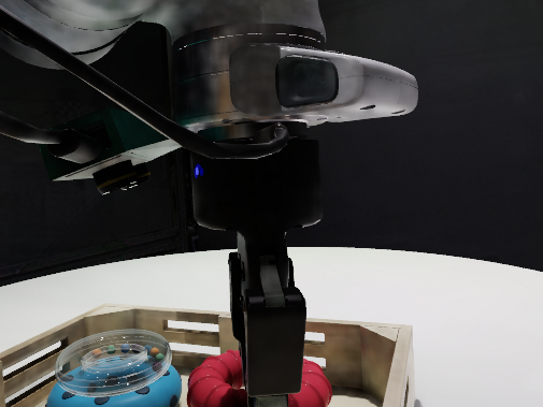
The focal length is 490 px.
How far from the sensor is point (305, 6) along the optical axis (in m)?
0.26

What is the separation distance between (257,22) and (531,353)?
1.269 ft

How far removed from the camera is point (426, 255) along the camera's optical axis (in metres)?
0.87

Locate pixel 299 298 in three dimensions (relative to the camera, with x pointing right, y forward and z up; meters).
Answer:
(0.013, 0.233, -0.044)

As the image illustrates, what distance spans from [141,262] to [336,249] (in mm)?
367

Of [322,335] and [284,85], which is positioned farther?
[322,335]

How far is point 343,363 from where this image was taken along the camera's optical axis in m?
0.39

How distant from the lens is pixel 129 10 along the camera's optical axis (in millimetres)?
223

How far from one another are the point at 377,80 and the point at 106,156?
4.79 inches

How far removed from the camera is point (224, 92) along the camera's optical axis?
0.24m

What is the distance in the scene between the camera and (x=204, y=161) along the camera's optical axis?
26.3 cm

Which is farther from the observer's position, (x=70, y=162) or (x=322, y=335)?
(x=322, y=335)

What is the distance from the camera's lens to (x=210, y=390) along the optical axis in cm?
30.4

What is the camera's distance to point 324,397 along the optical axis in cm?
31.4

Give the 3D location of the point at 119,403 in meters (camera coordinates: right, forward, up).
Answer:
(-0.101, 0.325, -0.132)

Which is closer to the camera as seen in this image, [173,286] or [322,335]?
[322,335]

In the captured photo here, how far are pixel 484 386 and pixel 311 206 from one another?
9.34 inches

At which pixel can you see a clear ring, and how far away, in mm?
(75,366), 329 mm
